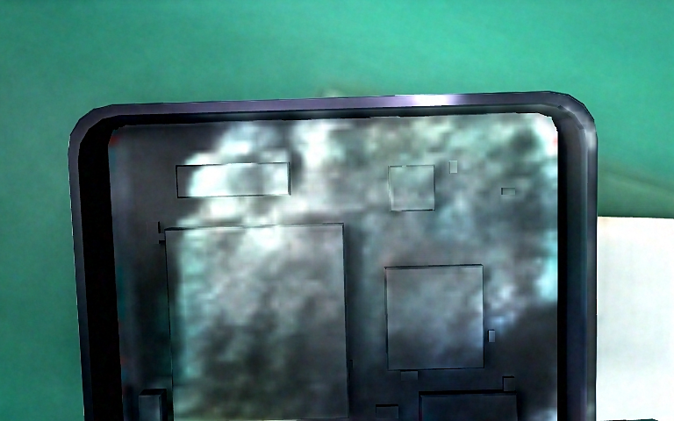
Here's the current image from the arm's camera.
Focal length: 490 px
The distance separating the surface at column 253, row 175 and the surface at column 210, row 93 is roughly 2.5 inches.
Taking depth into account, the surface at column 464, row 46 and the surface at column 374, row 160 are 2.7 inches apart.
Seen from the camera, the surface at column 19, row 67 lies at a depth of 5.0 inches.
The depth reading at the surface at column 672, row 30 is 4.9 inches.
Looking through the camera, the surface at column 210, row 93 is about 5.0 inches away.
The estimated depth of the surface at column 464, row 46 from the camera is 5.0 inches.
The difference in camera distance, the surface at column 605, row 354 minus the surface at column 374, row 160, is 2.1 inches.
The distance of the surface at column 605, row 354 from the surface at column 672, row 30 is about 3.4 inches.
